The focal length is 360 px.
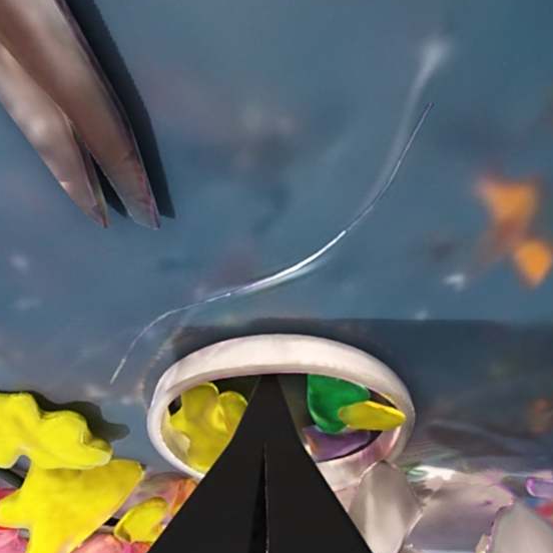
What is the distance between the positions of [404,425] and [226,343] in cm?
6.9

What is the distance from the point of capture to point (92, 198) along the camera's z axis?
70 millimetres

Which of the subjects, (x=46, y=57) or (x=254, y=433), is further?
(x=254, y=433)

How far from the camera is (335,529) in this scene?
0.065m

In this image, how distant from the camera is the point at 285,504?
69 mm

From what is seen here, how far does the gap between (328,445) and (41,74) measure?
13.7 centimetres

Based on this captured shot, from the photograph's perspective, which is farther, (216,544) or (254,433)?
(254,433)

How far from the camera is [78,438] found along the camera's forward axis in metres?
0.137

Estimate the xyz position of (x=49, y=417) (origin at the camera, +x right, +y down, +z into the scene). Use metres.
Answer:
(-0.078, 0.044, 0.135)

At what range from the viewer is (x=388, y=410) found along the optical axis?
0.383 ft

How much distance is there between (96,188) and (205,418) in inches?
3.31

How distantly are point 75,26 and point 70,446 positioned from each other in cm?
13.6

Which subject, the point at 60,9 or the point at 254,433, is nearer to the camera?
the point at 60,9

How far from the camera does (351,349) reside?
0.112 meters

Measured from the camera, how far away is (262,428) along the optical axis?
90mm

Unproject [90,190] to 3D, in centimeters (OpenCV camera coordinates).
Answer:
(-3.7, -1.9, 6.9)

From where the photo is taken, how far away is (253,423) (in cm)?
9.2
